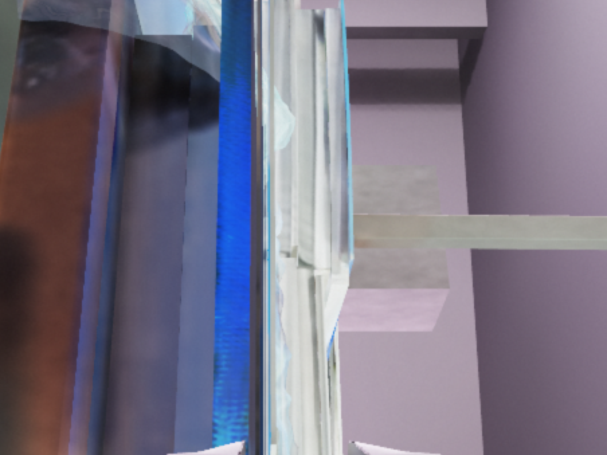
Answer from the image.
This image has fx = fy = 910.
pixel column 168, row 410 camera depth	383 mm.
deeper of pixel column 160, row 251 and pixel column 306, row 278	Pixel column 306, row 278.
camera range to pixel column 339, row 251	724 mm.
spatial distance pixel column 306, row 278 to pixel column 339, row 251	39 mm.
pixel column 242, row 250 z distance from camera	282 mm.
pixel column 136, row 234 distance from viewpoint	413 mm.
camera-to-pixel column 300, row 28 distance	803 mm.
